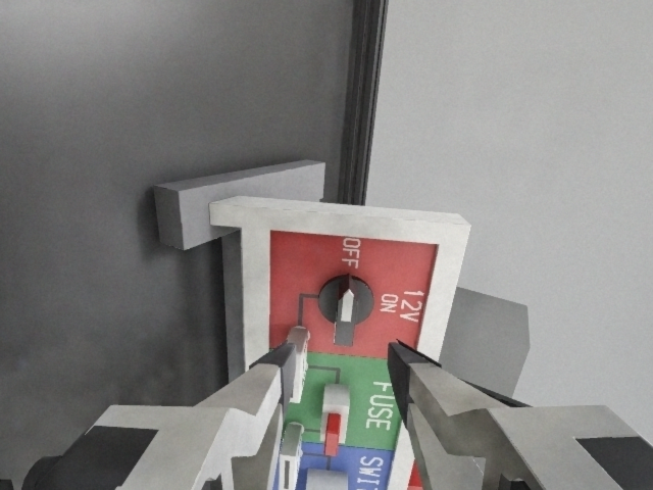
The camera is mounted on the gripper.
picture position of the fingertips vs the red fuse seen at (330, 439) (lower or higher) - Higher.
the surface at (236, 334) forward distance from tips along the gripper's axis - 8.7 cm.
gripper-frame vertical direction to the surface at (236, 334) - Down.
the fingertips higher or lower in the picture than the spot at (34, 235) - Lower.
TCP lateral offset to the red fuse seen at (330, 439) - Left 0.4 cm.
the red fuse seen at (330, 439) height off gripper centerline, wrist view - Down 7.5 cm.
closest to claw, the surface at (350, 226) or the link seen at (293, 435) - The surface at (350, 226).
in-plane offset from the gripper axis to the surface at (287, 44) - Left 3.3 cm / up 16.1 cm.
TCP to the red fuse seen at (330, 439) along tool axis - 3.7 cm.
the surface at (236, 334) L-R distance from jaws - Left 7.0 cm.
